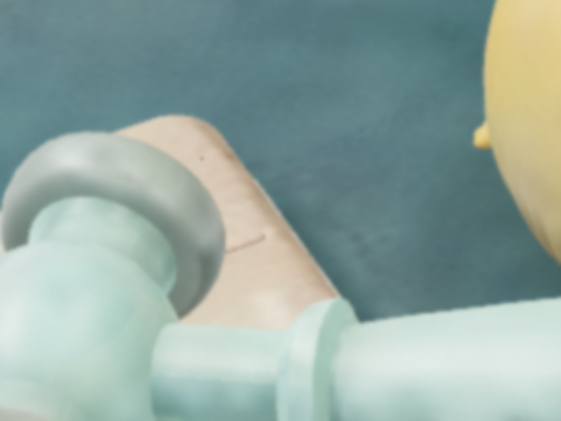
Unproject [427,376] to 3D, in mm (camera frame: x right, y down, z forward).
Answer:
(21, 24, 920)

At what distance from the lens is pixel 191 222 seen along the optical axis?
95.9cm

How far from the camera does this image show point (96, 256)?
0.943 meters

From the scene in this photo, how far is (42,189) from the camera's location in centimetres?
96.1

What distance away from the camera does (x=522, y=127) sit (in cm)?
111.5

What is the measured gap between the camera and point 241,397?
93.3cm

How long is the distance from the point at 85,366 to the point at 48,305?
0.035 feet

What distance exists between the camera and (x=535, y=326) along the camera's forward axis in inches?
36.15

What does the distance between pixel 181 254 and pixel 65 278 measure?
31 millimetres

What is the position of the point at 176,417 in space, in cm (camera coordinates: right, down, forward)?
(-1.5, 3.1, 93.8)

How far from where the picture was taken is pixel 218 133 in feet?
3.831

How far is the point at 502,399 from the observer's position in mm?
915

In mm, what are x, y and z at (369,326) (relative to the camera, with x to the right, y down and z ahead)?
(13, 17, 931)

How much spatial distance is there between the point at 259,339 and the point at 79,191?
4.2 centimetres

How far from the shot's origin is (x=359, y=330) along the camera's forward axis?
3.054 ft

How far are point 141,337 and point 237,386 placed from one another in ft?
0.054
